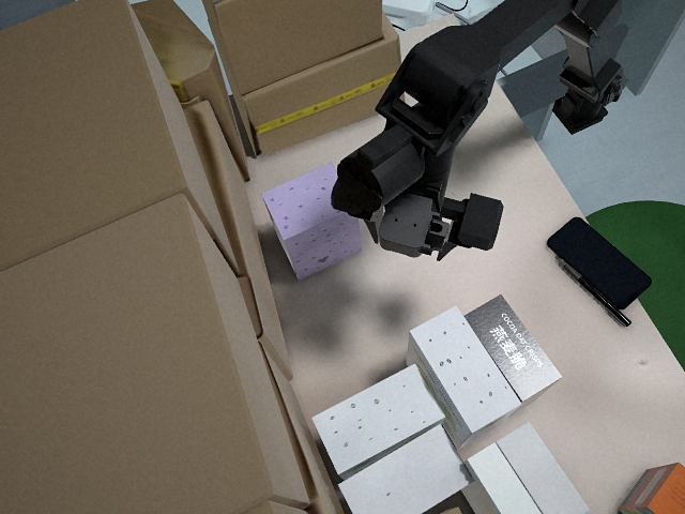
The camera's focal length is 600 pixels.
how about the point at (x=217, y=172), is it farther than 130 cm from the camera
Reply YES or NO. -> NO
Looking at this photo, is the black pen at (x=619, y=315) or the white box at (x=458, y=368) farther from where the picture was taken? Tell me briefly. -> The black pen is the farther one.
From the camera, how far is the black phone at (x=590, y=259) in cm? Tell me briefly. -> About 90.8 cm from the camera.
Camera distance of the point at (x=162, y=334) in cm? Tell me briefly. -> Depth: 46.1 cm.
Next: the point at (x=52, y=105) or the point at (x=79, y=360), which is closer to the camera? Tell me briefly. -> The closer one is the point at (x=79, y=360).
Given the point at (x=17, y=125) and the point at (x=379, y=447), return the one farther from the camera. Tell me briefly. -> The point at (x=379, y=447) is further.
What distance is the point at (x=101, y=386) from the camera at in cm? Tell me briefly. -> Roughly 44.8 cm.
